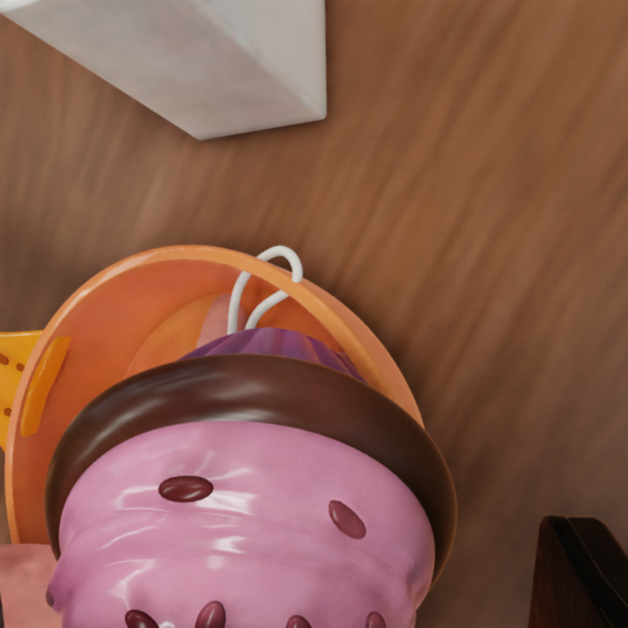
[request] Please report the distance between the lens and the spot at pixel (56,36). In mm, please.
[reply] Its depth is about 97 millimeters.
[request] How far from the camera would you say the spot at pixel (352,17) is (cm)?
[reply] Roughly 12.9 centimeters.
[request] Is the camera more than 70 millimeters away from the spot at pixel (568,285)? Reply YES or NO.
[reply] YES.
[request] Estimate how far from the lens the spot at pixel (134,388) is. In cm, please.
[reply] Approximately 6.5 centimeters.
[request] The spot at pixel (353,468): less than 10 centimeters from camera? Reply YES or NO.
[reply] YES.
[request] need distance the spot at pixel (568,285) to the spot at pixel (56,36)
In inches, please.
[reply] Around 3.9 inches, point to point.
